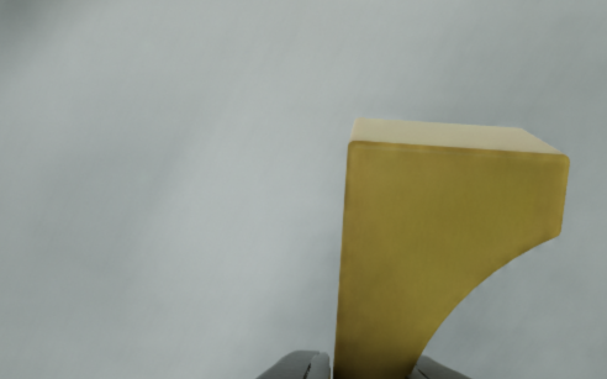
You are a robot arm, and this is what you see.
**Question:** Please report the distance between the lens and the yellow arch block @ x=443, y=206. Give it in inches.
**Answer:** 3.0 inches.

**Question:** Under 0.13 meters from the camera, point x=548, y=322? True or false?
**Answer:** False.

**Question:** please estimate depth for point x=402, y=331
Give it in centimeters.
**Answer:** 8.1 centimeters.

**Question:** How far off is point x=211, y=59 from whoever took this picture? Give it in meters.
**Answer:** 0.186 meters.

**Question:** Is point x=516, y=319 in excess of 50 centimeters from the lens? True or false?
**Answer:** False.

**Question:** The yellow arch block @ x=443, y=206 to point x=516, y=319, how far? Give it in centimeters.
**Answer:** 15.3 centimeters.

